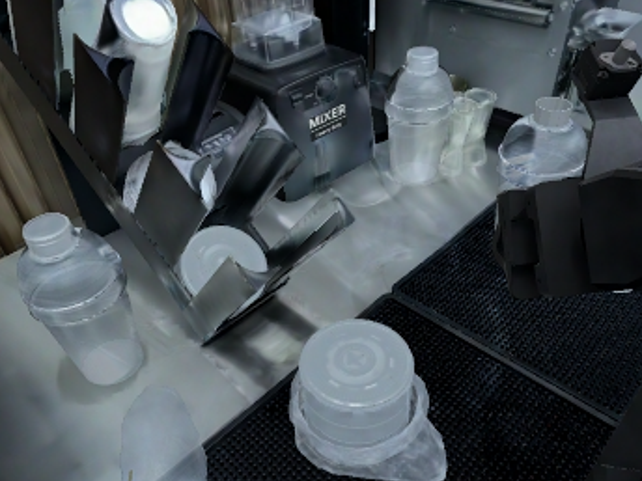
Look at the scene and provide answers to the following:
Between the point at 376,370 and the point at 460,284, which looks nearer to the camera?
the point at 376,370

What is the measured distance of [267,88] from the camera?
751 mm

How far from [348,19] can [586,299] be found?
55.3cm

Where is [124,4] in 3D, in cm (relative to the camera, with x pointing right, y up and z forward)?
(-16.1, 19.2, 45.5)

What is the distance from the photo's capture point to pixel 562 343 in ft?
1.93

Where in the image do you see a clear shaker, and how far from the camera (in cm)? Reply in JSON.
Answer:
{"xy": [418, 129], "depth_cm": 77.9}

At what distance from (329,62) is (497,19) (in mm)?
265

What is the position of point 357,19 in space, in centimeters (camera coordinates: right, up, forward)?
(5.8, 35.4, 90.6)

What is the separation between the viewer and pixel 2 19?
2.068 feet

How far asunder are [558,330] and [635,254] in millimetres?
386

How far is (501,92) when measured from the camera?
0.90 meters

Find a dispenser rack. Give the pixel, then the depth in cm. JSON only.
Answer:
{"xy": [260, 148], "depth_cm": 50.5}

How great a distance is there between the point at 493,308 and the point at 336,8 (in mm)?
522

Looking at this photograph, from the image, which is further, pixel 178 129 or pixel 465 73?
pixel 465 73

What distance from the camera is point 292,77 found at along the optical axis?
30.48 inches

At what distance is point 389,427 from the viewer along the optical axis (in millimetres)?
458

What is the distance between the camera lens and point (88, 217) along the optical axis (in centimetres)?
75.6

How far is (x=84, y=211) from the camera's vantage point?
0.75 meters
